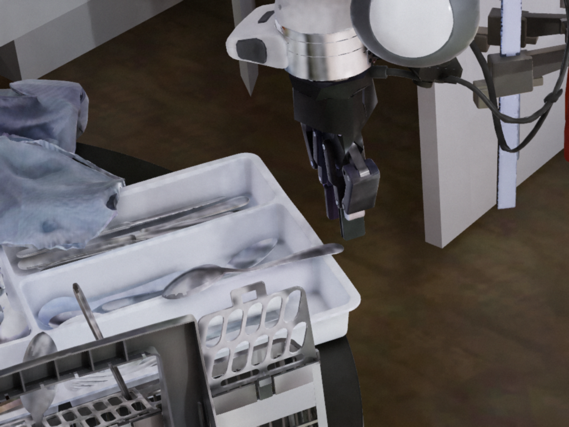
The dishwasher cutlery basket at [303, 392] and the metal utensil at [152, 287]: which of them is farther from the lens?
The metal utensil is farther.
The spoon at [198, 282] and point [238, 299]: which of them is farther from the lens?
The spoon at [198, 282] is farther.
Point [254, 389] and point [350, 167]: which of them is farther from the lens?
Point [350, 167] is farther.
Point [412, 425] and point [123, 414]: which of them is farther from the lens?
Point [412, 425] is farther.
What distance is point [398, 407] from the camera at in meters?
2.61 m from the camera.
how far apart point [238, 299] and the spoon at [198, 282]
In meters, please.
It's about 0.29 m.
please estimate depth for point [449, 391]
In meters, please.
2.63 m, roughly.
